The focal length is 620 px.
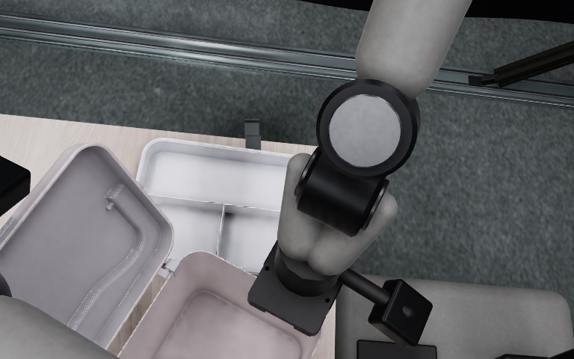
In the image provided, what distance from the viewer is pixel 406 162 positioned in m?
1.549

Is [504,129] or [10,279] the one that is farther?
[504,129]

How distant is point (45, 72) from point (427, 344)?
1.120 metres

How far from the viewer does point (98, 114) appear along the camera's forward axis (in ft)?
4.999

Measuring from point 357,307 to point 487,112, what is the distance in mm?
742

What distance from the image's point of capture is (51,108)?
4.981 feet

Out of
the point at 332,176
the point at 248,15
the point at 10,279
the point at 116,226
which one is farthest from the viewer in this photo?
the point at 248,15

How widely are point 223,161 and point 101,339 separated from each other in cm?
29.7

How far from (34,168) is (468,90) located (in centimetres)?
120.1

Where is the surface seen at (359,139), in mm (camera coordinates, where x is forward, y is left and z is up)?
(386, -45, 25)

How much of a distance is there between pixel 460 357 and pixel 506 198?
1.715 feet

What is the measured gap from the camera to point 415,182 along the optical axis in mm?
1527

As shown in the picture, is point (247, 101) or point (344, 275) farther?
point (247, 101)

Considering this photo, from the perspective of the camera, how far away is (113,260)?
1.897ft

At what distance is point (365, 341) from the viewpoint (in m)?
1.141

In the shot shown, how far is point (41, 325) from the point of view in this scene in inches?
9.18

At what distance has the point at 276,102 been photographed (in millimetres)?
1589

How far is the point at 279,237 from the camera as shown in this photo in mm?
475

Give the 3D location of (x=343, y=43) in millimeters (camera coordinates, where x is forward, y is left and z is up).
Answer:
(1695, -154, 372)

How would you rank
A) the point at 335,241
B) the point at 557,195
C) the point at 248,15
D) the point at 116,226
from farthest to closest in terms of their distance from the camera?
1. the point at 248,15
2. the point at 557,195
3. the point at 116,226
4. the point at 335,241

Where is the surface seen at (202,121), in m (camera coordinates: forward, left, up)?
(1.544, 0.211, 0.144)

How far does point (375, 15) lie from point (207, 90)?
4.056ft
